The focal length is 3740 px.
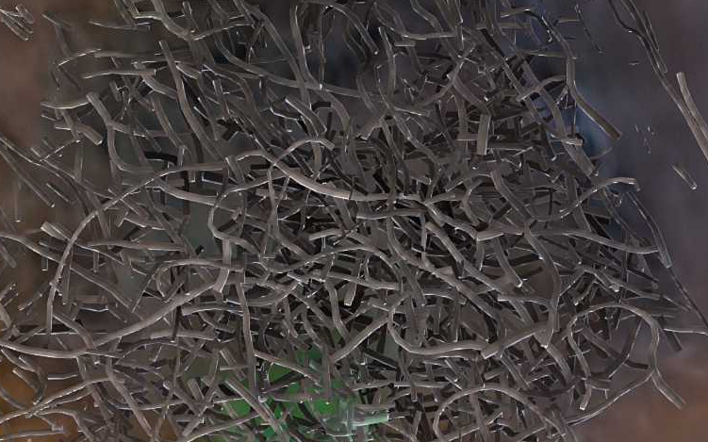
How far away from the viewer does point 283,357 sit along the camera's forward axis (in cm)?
202.9

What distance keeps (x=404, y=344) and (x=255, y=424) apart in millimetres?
92

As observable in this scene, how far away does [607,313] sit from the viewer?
2.075m

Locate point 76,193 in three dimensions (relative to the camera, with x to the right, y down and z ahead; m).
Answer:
(-0.152, -0.015, 2.054)

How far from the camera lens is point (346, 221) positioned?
2033 mm

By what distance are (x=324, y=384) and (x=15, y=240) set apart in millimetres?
205

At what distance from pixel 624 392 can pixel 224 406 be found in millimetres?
215

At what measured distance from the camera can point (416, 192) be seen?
81.28 inches

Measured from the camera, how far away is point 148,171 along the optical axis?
2.053m

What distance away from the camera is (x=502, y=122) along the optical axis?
6.883ft

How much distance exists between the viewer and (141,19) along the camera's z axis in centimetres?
210.6

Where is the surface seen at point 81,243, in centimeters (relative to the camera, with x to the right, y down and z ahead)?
(-14.9, 1.2, 205.2)

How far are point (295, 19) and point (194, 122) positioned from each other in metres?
0.085

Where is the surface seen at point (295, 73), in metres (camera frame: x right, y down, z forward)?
(-0.032, -0.081, 2.057)

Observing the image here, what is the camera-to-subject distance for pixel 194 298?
80.17 inches

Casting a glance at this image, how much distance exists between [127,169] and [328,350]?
15.3 centimetres

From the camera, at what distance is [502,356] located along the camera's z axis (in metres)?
2.002

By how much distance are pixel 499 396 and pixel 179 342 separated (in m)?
0.178
